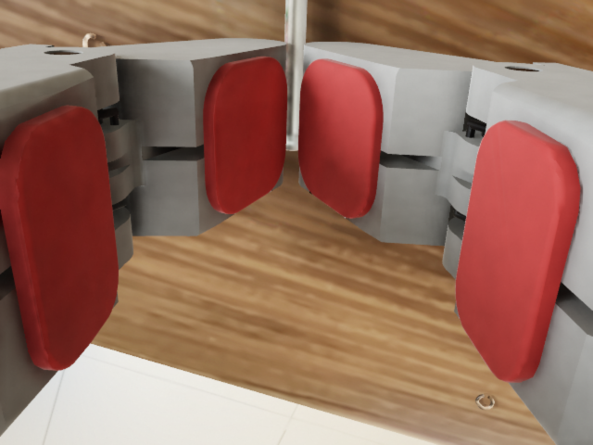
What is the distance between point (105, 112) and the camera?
9.4cm

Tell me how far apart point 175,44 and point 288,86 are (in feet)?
0.102

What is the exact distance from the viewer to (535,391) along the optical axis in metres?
0.065

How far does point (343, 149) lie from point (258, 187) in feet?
0.073

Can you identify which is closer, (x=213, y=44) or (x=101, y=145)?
(x=101, y=145)

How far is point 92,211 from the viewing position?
7.2 centimetres

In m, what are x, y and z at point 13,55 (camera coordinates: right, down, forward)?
(-0.043, -0.026, 0.085)

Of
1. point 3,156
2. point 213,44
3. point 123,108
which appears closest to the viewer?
point 3,156

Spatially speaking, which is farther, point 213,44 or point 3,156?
point 213,44

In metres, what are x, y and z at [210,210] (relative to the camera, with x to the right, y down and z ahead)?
(-0.017, -0.002, 0.112)

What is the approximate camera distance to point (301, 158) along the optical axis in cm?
13.1

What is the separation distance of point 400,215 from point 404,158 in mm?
12

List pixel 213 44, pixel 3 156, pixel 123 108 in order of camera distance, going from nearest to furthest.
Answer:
pixel 3 156, pixel 123 108, pixel 213 44

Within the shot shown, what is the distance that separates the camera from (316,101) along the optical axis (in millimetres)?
120

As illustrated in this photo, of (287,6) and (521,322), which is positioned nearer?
(521,322)

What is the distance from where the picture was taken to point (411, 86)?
9.8cm

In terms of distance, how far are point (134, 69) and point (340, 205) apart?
49 millimetres

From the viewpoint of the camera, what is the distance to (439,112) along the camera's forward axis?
0.100 meters

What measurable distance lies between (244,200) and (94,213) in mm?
49

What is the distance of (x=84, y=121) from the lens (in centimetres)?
6.8

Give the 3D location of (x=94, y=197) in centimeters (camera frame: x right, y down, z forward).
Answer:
(-2.6, -0.3, 7.2)

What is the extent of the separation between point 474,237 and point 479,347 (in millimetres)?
15

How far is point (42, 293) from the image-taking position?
0.061 m
